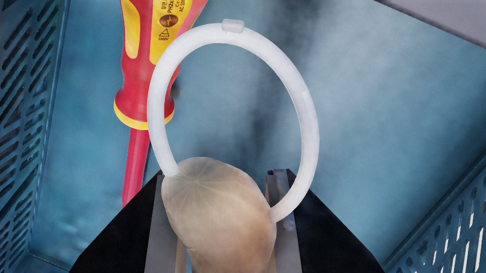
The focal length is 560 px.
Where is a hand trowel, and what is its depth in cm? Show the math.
Pixel: (228, 218)
Edges: (161, 194), (316, 163)
Apparent span = √((316 − 161)² + (194 − 163)²) = 158 px
Real span ≈ 2.8 cm
Distance = focal length × real span / apparent span = 560 × 2.8 / 158 = 9.9 cm
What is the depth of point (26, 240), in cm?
32.6
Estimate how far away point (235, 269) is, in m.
0.105
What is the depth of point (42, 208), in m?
0.319
